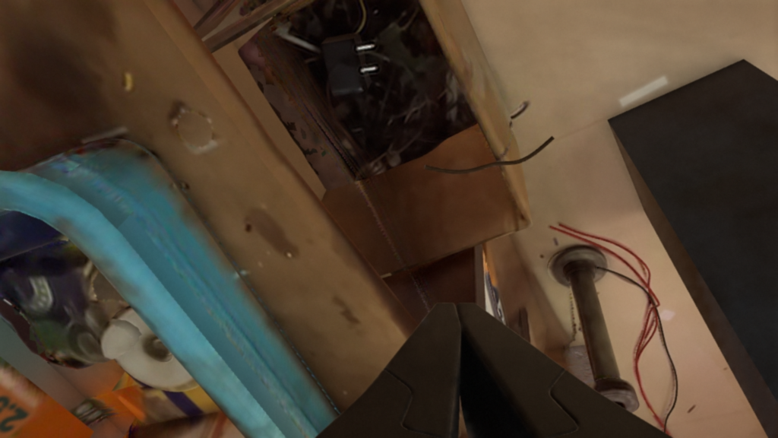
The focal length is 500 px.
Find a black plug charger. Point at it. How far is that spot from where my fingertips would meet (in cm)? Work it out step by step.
Where the fingertips would meet: at (453, 326), depth: about 10.9 cm
Black plug charger: at (347, 77), depth: about 44.5 cm
Ahead = object depth - fingertip depth = 44.5 - 10.9 = 33.6 cm
Right of the fingertips: about -5.0 cm
Down from the fingertips: about -14.8 cm
Total distance = sqrt(ahead^2 + right^2 + down^2) = sqrt(33.6^2 + (-5.0)^2 + (-14.8)^2) = 37.1 cm
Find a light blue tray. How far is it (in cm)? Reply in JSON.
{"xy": [200, 299], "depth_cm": 20.2}
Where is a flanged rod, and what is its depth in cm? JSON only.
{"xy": [602, 358], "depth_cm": 54.9}
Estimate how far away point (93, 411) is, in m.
0.312
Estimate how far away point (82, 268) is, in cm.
21.4
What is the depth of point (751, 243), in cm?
34.6
